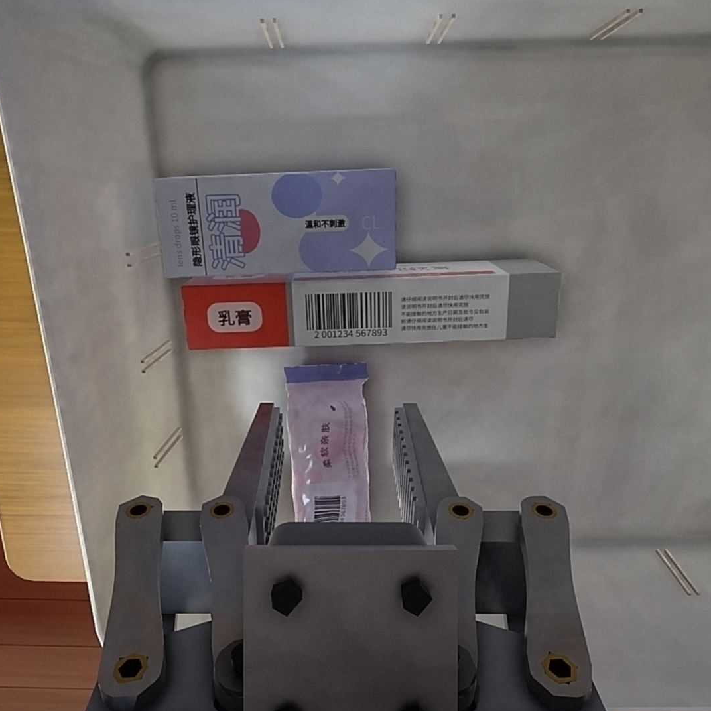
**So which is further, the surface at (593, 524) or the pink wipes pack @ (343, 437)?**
I'd go with the surface at (593, 524).

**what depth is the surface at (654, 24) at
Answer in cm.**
Roughly 20.3 cm.

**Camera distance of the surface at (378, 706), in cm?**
I'd estimate 7.2 cm.

